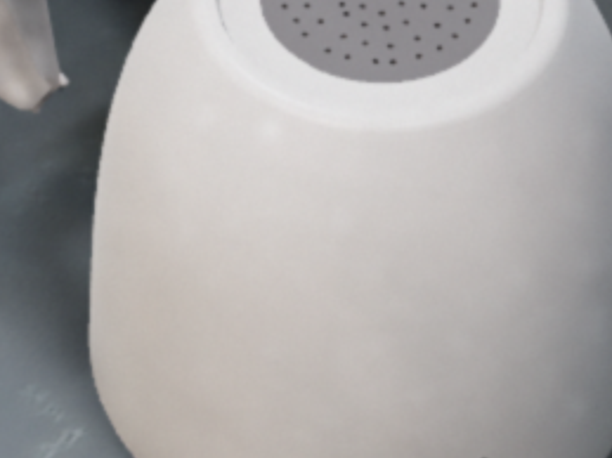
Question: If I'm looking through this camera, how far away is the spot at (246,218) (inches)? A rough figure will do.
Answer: ~27 inches

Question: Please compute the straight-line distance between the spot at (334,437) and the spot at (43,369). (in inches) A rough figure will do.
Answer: ~4 inches

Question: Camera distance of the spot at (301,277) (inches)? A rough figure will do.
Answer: ~27 inches

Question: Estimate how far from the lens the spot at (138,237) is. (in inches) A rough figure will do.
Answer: ~28 inches

